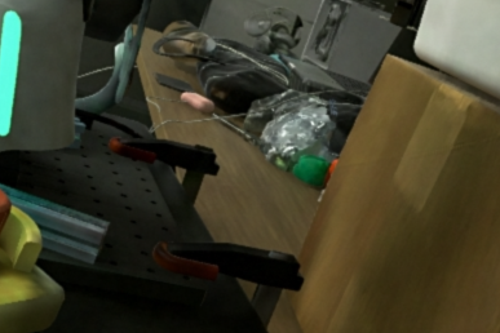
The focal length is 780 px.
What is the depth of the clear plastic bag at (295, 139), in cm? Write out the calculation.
Physical size ≈ 13.9 cm
Edges: (258, 148), (333, 131)
Size in the image = √((333 - 258)² + (148 - 131)²) = 77 px
Depth = focal length · physical size / size in the image = 780 · 13.9 / 77 = 140.8 cm
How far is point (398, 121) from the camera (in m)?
0.66
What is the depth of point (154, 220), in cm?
59.0
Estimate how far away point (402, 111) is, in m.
0.66
